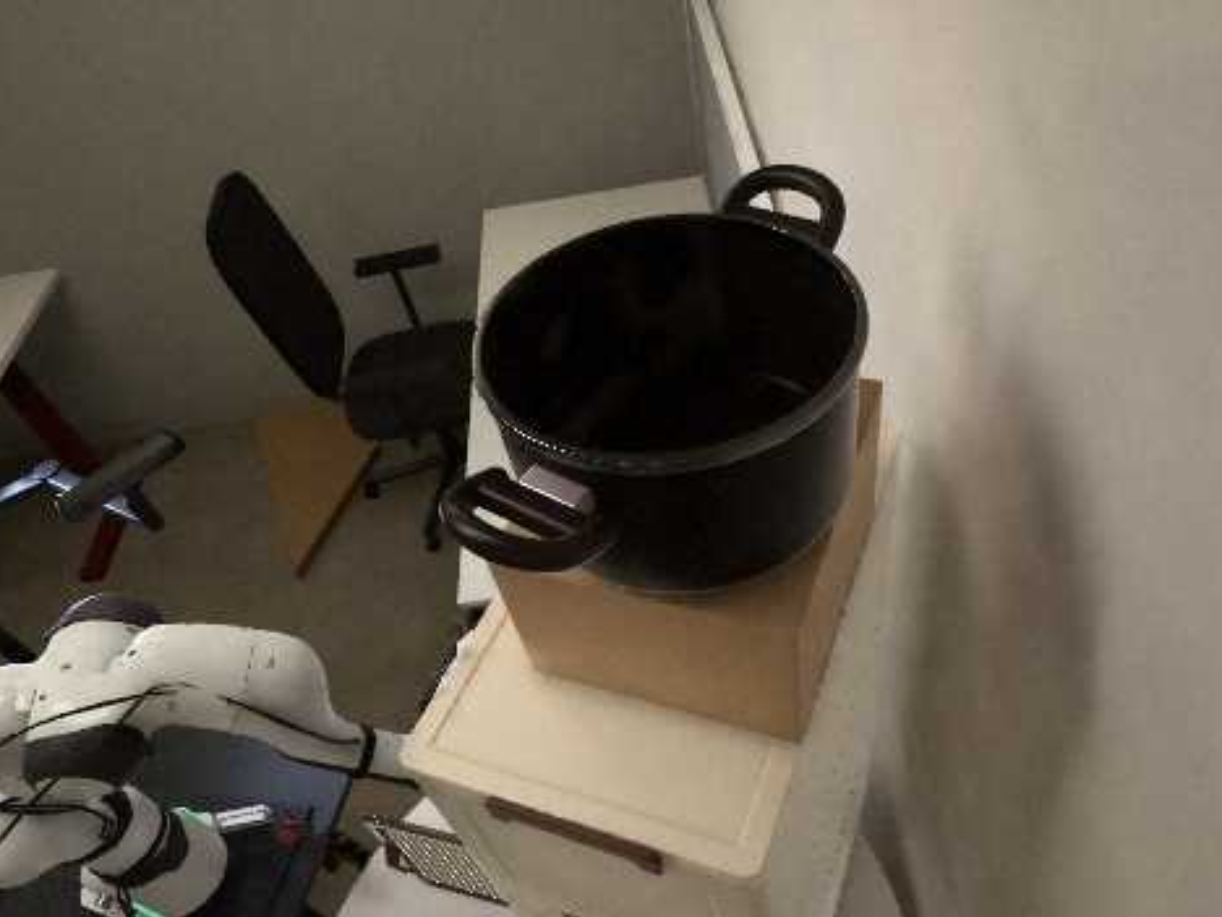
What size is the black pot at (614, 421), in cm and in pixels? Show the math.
Real span ≈ 24.4 cm
Edge pixels: (472, 347), (858, 395)
Span in the image = √((858 - 472)² + (395 - 347)²) = 389 px
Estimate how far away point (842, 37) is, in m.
1.015
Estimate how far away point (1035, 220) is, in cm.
58.6
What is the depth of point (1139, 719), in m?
0.549
